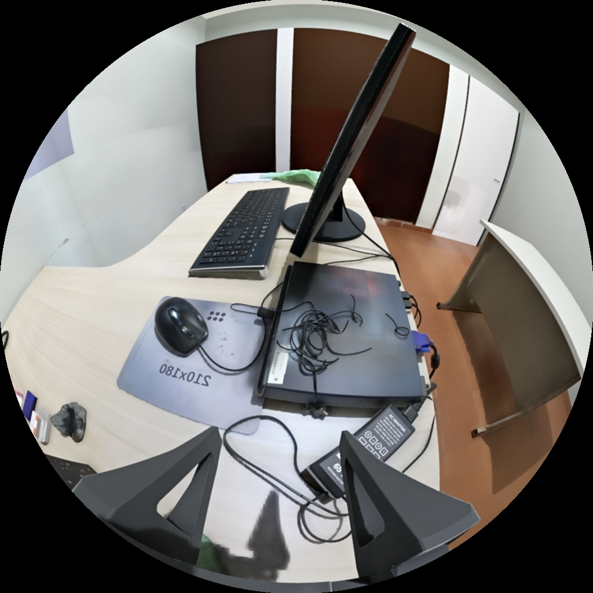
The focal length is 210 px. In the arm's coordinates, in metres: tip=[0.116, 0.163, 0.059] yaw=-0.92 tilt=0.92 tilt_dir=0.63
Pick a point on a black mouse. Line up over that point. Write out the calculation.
Black mouse: at (178, 319)
Spot straight below the gripper: (284, 444)
Error right in the image: about -0.145 m
Error up in the image: about 0.134 m
Image right, in the arm's axes = (cos(yaw), sin(yaw)) = (cos(-0.92), sin(-0.92)) = (0.606, -0.796)
Image up, in the arm's axes = (-sin(yaw), cos(yaw)) = (0.796, 0.606)
Move = error right * image right + error up * image up = -0.145 * (0.606, -0.796) + 0.134 * (0.796, 0.606) = (0.019, 0.197) m
Goal = tip + move = (0.116, 0.163) + (0.019, 0.197) = (0.135, 0.360) m
Distance to move = sqrt(0.019^2 + 0.197^2) = 0.198 m
Lined up to begin with (within 0.02 m)? 0.198 >= 0.02, so no
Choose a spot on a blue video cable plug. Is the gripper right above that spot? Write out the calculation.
Blue video cable plug: at (421, 341)
Spot straight below the gripper: (284, 444)
Error right in the image: about 0.179 m
Error up in the image: about 0.109 m
Image right, in the arm's axes = (cos(yaw), sin(yaw)) = (cos(-0.92), sin(-0.92)) = (0.606, -0.796)
Image up, in the arm's axes = (-sin(yaw), cos(yaw)) = (0.796, 0.606)
Move = error right * image right + error up * image up = 0.179 * (0.606, -0.796) + 0.109 * (0.796, 0.606) = (0.195, -0.076) m
Goal = tip + move = (0.116, 0.163) + (0.195, -0.076) = (0.311, 0.087) m
Distance to move = sqrt(0.195^2 + (-0.076)^2) = 0.209 m
Lined up (within 0.02 m)? 0.209 >= 0.02, so no
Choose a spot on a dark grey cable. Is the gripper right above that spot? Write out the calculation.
Dark grey cable: at (309, 501)
Spot straight below the gripper: (284, 444)
Error right in the image: about 0.022 m
Error up in the image: about -0.060 m
Image right, in the arm's axes = (cos(yaw), sin(yaw)) = (cos(-0.92), sin(-0.92)) = (0.606, -0.796)
Image up, in the arm's axes = (-sin(yaw), cos(yaw)) = (0.796, 0.606)
Move = error right * image right + error up * image up = 0.022 * (0.606, -0.796) + (-0.060) * (0.796, 0.606) = (-0.034, -0.054) m
Goal = tip + move = (0.116, 0.163) + (-0.034, -0.054) = (0.082, 0.109) m
Distance to move = sqrt((-0.034)^2 + (-0.054)^2) = 0.064 m
Lined up (within 0.02 m)? 0.064 >= 0.02, so no
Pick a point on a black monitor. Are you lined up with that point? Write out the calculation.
Black monitor: at (344, 226)
Spot straight below the gripper: (284, 444)
Error right in the image: about 0.124 m
Error up in the image: about 0.420 m
Image right, in the arm's axes = (cos(yaw), sin(yaw)) = (cos(-0.92), sin(-0.92)) = (0.606, -0.796)
Image up, in the arm's axes = (-sin(yaw), cos(yaw)) = (0.796, 0.606)
Move = error right * image right + error up * image up = 0.124 * (0.606, -0.796) + 0.420 * (0.796, 0.606) = (0.409, 0.156) m
Goal = tip + move = (0.116, 0.163) + (0.409, 0.156) = (0.525, 0.319) m
Distance to move = sqrt(0.409^2 + 0.156^2) = 0.438 m
Lined up (within 0.02 m)? 0.438 >= 0.02, so no
